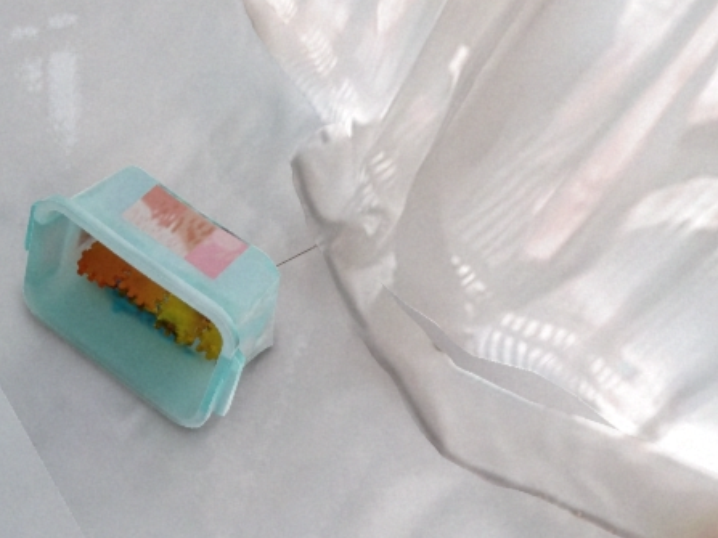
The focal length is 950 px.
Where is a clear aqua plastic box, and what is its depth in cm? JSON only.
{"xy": [206, 267], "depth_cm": 90.5}
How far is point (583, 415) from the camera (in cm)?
107.3
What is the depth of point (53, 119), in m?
1.178
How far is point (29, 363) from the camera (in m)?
0.991
